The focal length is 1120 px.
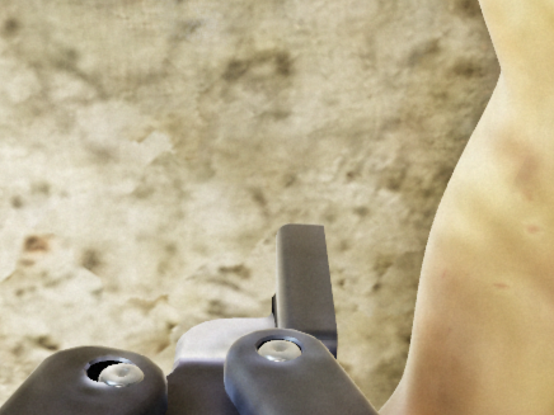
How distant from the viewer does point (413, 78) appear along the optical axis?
178mm

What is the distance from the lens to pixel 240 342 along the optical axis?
0.406ft

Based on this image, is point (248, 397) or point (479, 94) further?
point (479, 94)

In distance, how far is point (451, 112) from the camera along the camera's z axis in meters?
0.18

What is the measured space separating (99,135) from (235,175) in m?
0.02

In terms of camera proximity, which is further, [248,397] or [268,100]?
[268,100]

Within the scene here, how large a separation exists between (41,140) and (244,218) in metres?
0.04

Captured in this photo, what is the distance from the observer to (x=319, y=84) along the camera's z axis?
0.18m

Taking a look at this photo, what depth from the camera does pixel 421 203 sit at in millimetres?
193

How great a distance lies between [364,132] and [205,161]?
27mm

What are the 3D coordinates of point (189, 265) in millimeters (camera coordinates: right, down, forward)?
(-15, 10, 197)

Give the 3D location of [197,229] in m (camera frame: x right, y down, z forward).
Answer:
(-0.014, 0.004, 0.192)

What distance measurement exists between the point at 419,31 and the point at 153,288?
0.07 metres

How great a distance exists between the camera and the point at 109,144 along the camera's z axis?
0.592ft

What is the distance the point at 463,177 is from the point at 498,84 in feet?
0.05

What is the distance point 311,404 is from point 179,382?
20mm

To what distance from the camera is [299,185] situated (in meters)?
0.19

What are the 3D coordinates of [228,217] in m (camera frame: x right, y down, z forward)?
(-0.008, 0.002, 0.191)

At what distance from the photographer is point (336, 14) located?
0.559 ft

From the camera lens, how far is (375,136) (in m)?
0.18
